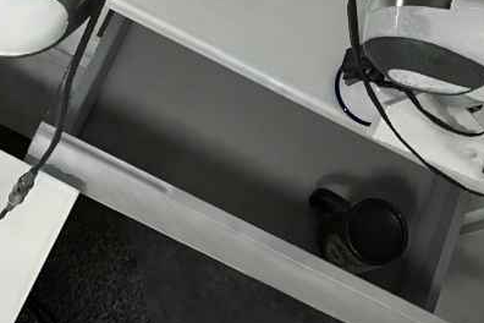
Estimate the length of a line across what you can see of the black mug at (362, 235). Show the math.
Actual span: about 11.9 cm
Endpoints: (319, 227), (406, 244)
Span in the image = sqrt((406 - 319)^2 + (244 - 227)^2) = 89 px
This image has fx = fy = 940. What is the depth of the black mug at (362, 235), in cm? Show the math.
Distance from the camera = focal length * actual span / span in the image = 940 * 11.9 / 89 = 125.7 cm
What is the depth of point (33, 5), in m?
0.561
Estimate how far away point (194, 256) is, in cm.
196.6
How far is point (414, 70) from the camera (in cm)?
78.2
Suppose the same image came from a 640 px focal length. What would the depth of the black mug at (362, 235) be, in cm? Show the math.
Distance from the camera = focal length * actual span / span in the image = 640 * 11.9 / 89 = 85.6 cm
